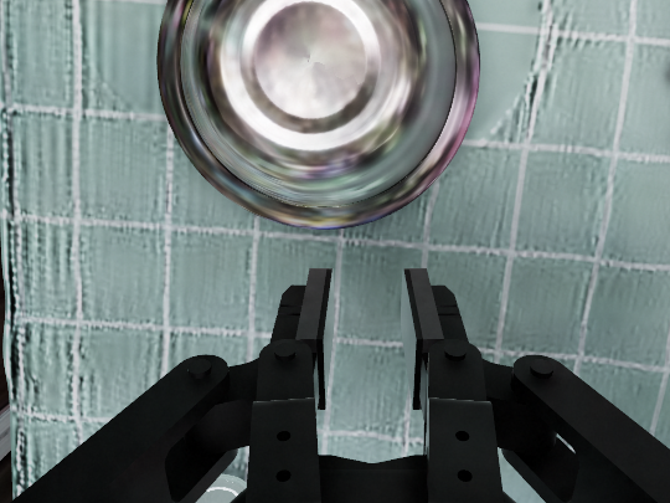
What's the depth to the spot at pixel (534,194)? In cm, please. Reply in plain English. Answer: Measured from the camera, the spot at pixel (534,194) is 26.5 centimeters away.
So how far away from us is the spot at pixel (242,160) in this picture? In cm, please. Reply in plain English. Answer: The spot at pixel (242,160) has a depth from the camera of 23.0 centimeters.
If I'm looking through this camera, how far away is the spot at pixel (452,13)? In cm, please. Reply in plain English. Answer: In camera coordinates, the spot at pixel (452,13) has a depth of 24.5 centimeters.
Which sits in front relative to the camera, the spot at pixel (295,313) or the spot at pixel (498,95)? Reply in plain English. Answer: Weighing the spot at pixel (295,313) against the spot at pixel (498,95) for camera distance, the nearer is the spot at pixel (295,313).
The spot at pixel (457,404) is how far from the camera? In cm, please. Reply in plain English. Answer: The image puts the spot at pixel (457,404) at a depth of 11.7 centimeters.
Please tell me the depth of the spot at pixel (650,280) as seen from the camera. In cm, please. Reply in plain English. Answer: Along the camera's viewing axis, the spot at pixel (650,280) is 26.8 centimeters out.
